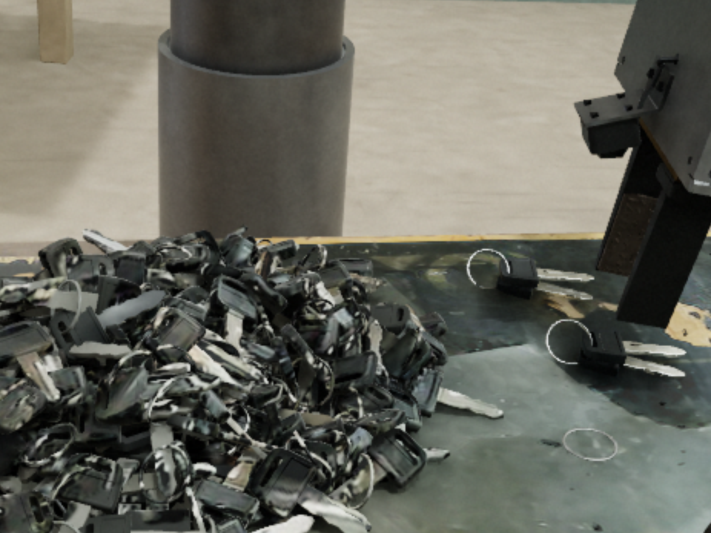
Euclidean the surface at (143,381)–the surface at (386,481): 120 millimetres
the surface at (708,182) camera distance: 550 millimetres
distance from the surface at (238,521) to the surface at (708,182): 243 millimetres
